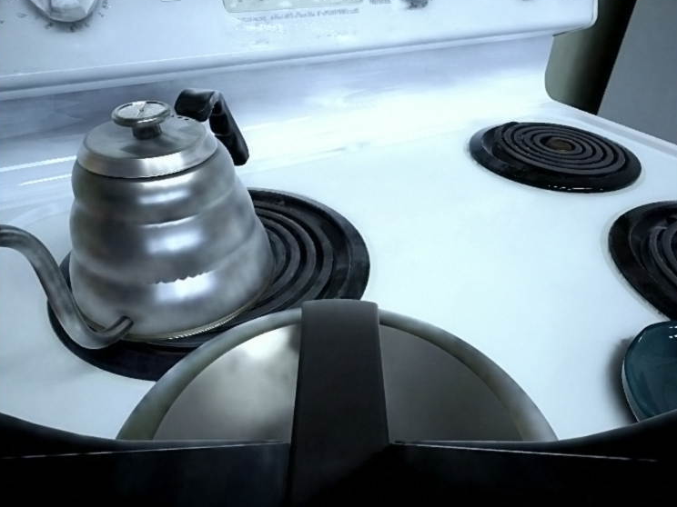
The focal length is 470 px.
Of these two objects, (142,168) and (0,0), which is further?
(0,0)

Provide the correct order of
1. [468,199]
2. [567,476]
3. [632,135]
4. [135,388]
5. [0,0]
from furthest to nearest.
[632,135] > [468,199] > [0,0] > [135,388] > [567,476]

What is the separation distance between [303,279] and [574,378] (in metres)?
0.191

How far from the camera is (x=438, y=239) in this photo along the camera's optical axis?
41.2cm

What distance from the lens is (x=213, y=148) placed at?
0.945 ft

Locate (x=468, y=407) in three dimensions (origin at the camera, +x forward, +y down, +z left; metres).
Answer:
(0.108, 0.036, -0.030)

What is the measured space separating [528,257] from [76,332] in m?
0.332

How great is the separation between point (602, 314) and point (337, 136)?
1.185 feet

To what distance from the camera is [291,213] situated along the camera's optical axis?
0.422m

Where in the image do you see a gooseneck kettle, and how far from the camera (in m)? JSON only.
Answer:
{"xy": [221, 253], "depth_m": 0.290}

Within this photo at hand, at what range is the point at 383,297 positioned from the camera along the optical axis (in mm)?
348

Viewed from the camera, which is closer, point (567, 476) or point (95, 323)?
point (567, 476)

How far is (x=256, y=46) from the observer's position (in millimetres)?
441

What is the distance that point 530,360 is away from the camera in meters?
0.300

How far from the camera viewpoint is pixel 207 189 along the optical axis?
276mm

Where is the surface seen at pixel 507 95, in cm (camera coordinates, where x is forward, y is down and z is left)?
(68.9, -23.3, -25.0)

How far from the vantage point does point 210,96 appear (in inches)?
13.67

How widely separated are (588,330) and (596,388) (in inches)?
2.05
